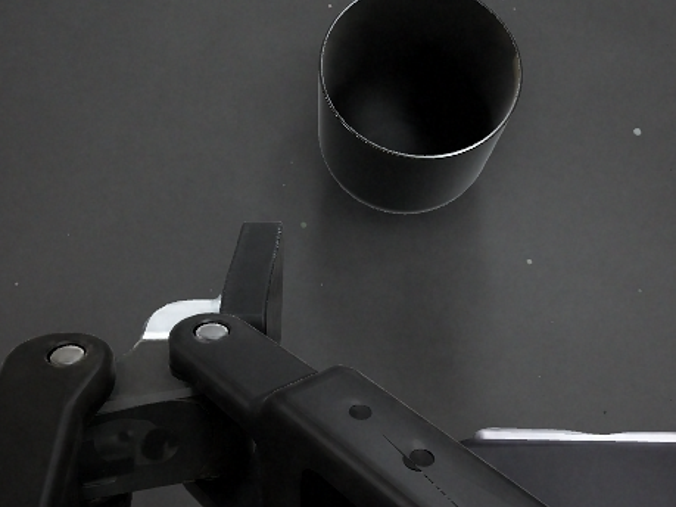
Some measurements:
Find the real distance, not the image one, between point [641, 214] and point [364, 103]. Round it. 9 cm
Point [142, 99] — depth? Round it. 27 cm
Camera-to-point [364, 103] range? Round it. 27 cm
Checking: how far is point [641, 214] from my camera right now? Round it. 27 cm
